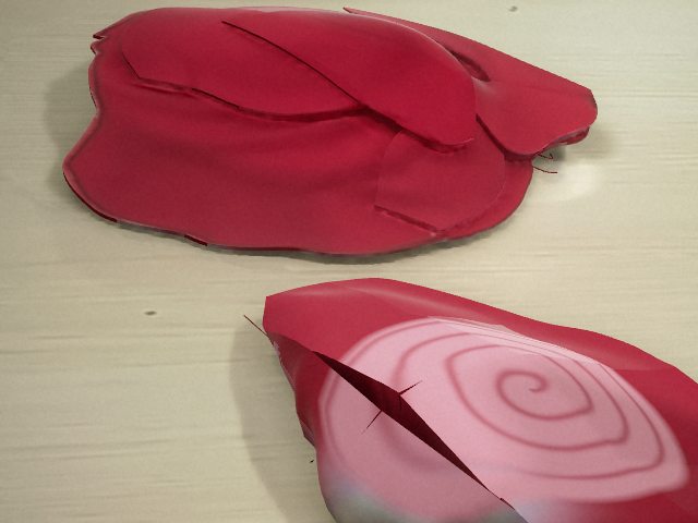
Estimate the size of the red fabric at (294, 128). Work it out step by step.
Real size ≈ 17.6 cm
Endpoints: (94, 115), (554, 147)
Size in pixels = √((554 - 94)² + (147 - 115)²) = 461 px
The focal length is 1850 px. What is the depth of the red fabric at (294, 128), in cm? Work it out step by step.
Depth = focal length · real size / size in pixels = 1850 · 17.6 / 461 = 70.6 cm
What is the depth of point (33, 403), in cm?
56.7
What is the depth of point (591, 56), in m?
0.81
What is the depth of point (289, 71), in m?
0.69
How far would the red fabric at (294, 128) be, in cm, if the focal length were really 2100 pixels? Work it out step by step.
Depth = focal length · real size / size in pixels = 2100 · 17.6 / 461 = 80.2 cm
